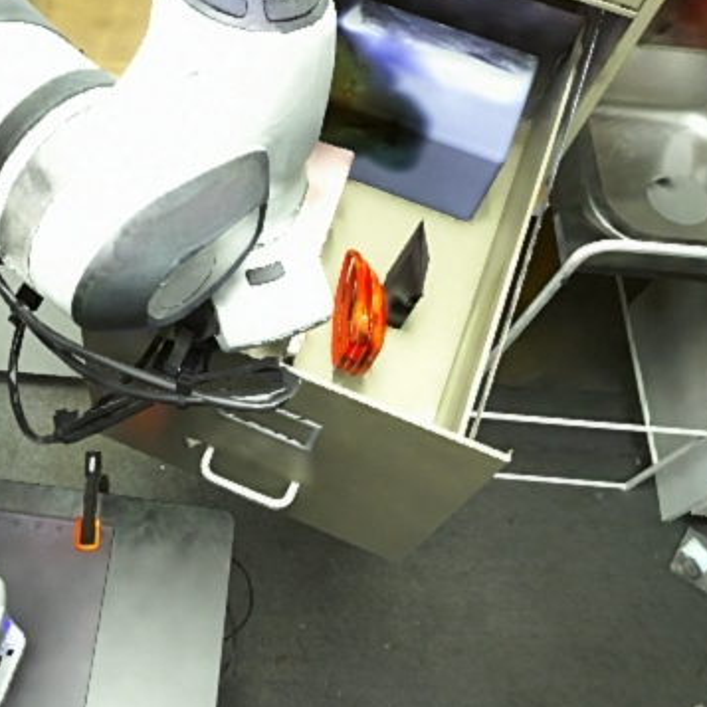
pixel (476, 385) depth estimate	32 in.
pixel (694, 177) or pixel (500, 199) nearer camera	Pixel (500, 199).
pixel (44, 78) depth	13 in.
camera-to-pixel (244, 561) distance	74 in.
